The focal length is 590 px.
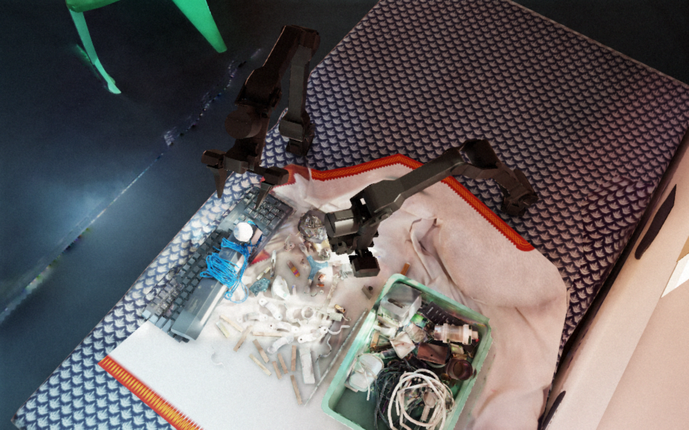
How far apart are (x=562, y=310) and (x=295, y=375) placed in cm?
68.3

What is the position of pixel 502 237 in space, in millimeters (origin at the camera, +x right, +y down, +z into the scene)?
(424, 61, 1581)

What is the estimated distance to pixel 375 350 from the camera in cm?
144.0

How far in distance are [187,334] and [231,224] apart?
0.333 m

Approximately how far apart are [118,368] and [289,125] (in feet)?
2.431

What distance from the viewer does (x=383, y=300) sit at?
4.658 feet

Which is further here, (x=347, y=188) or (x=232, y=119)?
(x=347, y=188)

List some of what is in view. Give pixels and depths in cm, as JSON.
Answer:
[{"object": "long grey bar", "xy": [189, 328], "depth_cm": 138.4}, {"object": "filter cartridge", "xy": [442, 333], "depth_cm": 139.2}, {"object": "cream squarish block", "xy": [403, 345], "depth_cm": 141.5}]

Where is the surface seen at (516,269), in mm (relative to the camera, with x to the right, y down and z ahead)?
(448, 143, 1534)

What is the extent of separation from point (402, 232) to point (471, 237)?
18.3 centimetres

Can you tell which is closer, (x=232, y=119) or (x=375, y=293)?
(x=232, y=119)

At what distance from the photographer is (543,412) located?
1.356 meters

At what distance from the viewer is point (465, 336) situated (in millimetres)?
1376

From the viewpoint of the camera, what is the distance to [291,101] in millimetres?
1533

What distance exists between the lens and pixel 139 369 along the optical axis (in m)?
1.406

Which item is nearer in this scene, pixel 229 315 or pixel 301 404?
pixel 301 404

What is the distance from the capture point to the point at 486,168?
49.92 inches

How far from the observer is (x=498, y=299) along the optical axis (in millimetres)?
1495
